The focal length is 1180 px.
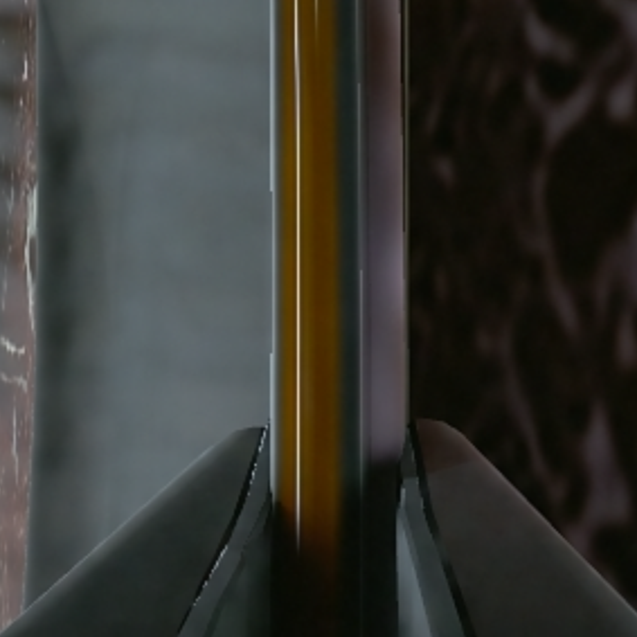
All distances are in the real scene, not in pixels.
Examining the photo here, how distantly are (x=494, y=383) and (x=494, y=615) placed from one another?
84 millimetres

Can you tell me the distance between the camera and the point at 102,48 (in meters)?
0.219

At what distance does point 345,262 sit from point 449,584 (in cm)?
1.7

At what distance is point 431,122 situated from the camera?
0.459 ft

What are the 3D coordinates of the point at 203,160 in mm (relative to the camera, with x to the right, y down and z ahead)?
(-14, -19, 141)

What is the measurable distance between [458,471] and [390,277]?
0.43 inches

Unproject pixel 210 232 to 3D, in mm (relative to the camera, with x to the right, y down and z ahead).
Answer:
(-12, -10, 136)

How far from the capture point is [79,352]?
23.5 centimetres

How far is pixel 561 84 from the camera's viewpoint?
11.8 cm

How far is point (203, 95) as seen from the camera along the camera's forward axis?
0.463 feet

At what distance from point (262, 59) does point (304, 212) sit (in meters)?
0.055

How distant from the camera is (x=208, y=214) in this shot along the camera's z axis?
0.451 ft

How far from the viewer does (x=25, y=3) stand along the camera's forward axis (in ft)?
1.128

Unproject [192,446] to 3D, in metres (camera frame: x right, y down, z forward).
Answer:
(-0.015, 0.015, 0.144)

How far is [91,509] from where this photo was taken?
226mm

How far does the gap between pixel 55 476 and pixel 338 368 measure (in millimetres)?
194

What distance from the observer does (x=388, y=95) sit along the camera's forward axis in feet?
0.211
